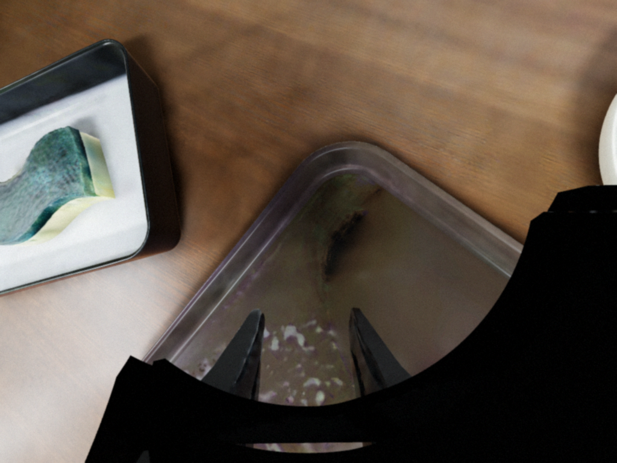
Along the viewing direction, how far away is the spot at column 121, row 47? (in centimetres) 20.6 centimetres
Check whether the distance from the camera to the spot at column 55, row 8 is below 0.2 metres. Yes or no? no
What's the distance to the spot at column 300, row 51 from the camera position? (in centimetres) 21.7 centimetres
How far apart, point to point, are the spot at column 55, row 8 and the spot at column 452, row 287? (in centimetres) 50.3 centimetres
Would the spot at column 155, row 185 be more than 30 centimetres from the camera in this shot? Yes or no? no
